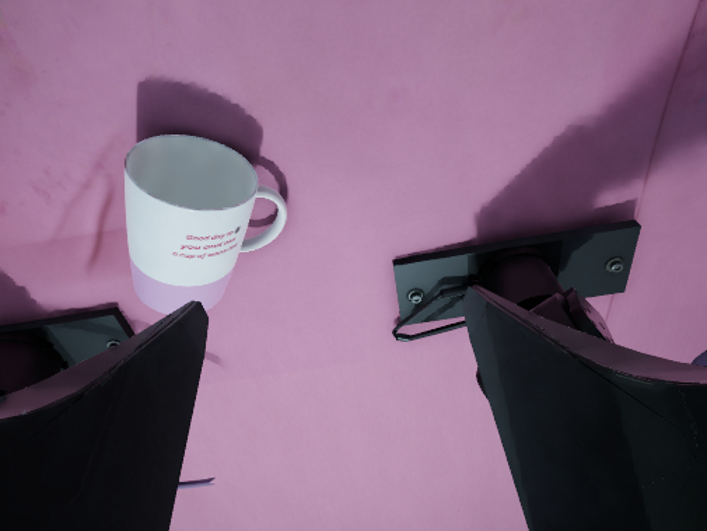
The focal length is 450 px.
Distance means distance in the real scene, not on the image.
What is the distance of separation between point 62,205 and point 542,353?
371 millimetres

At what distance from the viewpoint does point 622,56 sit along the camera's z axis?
32.4cm

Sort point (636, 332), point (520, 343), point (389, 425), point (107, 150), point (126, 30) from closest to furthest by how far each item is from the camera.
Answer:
point (520, 343), point (126, 30), point (107, 150), point (636, 332), point (389, 425)

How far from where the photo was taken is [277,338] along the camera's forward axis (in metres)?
0.45

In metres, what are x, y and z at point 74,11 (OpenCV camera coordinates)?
(-0.167, -0.152, 0.271)

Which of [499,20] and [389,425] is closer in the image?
[499,20]

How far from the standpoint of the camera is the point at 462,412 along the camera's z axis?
0.54 meters

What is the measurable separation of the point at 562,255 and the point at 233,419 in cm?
39.5

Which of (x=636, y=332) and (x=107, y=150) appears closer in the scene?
(x=107, y=150)

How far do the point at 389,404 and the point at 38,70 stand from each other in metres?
0.44

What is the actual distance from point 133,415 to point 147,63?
26.3 cm

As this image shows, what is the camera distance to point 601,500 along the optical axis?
83 mm

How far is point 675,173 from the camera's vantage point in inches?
15.15

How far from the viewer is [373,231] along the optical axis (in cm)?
37.8

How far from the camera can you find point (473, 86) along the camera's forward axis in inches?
12.49

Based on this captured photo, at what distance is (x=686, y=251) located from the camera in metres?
0.43

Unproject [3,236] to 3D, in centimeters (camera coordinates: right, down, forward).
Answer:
(-28.3, -2.4, 36.5)

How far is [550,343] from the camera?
9.6cm

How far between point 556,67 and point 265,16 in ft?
0.66

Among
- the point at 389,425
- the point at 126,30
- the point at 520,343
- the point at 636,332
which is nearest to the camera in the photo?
the point at 520,343

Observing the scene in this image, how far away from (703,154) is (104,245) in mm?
503

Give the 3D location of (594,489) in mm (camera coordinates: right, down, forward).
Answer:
(45, 42, 85)
